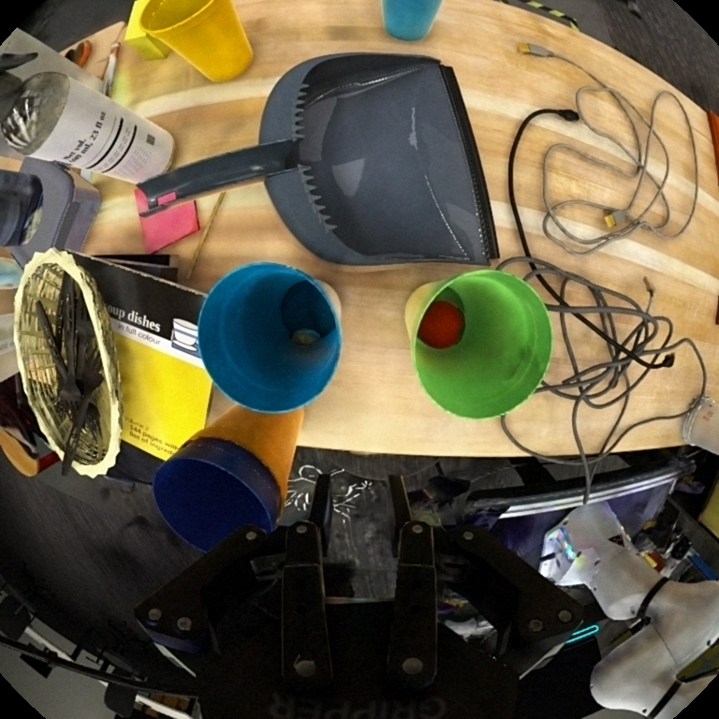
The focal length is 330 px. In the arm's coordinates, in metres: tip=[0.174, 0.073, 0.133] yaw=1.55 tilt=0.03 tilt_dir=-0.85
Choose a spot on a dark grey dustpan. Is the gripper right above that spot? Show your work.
Dark grey dustpan: at (402, 140)
Spot straight below the gripper: (364, 374)
Offset right in the image ≈ 0.038 m
Offset up in the image ≈ 0.236 m
Image right, in the arm's axes = (cos(yaw), sin(yaw)) = (cos(1.55), sin(1.55)) = (0.021, 1.000)
Image up, in the arm's axes = (-sin(yaw), cos(yaw)) = (-1.000, 0.021)
Move = offset right × image right + offset up × image up = 0.038 × (0.021, 1.000) + 0.236 × (-1.000, 0.021) = (-0.235, 0.043) m
Target = tip + move = (0.174, 0.073) + (-0.235, 0.043) = (-0.061, 0.116) m
Distance to move = √((-0.235)² + 0.043²) = 0.239 m
Lined up (within 0.02 m)? 0.239 ≥ 0.02, so no
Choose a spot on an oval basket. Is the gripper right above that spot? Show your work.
Oval basket: at (112, 420)
Spot straight below the gripper: (364, 374)
Offset right in the image ≈ -0.222 m
Offset up in the image ≈ -0.010 m
Image right, in the arm's axes = (cos(yaw), sin(yaw)) = (cos(1.55), sin(1.55)) = (0.021, 1.000)
Image up, in the arm's axes = (-sin(yaw), cos(yaw)) = (-1.000, 0.021)
Move = offset right × image right + offset up × image up = -0.222 × (0.021, 1.000) + (-0.010) × (-1.000, 0.021) = (0.005, -0.222) m
Target = tip + move = (0.174, 0.073) + (0.005, -0.222) = (0.179, -0.149) m
Distance to move = √(0.005² + (-0.222)²) = 0.222 m
Lined up (within 0.02 m)? 0.222 ≥ 0.02, so no
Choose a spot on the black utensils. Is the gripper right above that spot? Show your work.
Black utensils: at (65, 374)
Spot straight below the gripper: (364, 374)
Offset right in the image ≈ -0.304 m
Offset up in the image ≈ 0.027 m
Image right, in the arm's axes = (cos(yaw), sin(yaw)) = (cos(1.55), sin(1.55)) = (0.021, 1.000)
Image up, in the arm's axes = (-sin(yaw), cos(yaw)) = (-1.000, 0.021)
Move = offset right × image right + offset up × image up = -0.304 × (0.021, 1.000) + 0.027 × (-1.000, 0.021) = (-0.033, -0.303) m
Target = tip + move = (0.174, 0.073) + (-0.033, -0.303) = (0.141, -0.230) m
Distance to move = √((-0.033)² + (-0.303)²) = 0.305 m
Lined up (within 0.02 m)? 0.305 ≥ 0.02, so no
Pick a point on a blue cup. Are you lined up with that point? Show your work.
Blue cup: at (277, 305)
Spot straight below the gripper: (364, 374)
Offset right in the image ≈ -0.084 m
Offset up in the image ≈ 0.073 m
Image right, in the arm's axes = (cos(yaw), sin(yaw)) = (cos(1.55), sin(1.55)) = (0.021, 1.000)
Image up, in the arm's axes = (-sin(yaw), cos(yaw)) = (-1.000, 0.021)
Move = offset right × image right + offset up × image up = -0.084 × (0.021, 1.000) + 0.073 × (-1.000, 0.021) = (-0.075, -0.082) m
Target = tip + move = (0.174, 0.073) + (-0.075, -0.082) = (0.099, -0.009) m
Distance to move = √((-0.075)² + (-0.082)²) = 0.111 m
Lined up (within 0.02 m)? 0.111 ≥ 0.02, so no
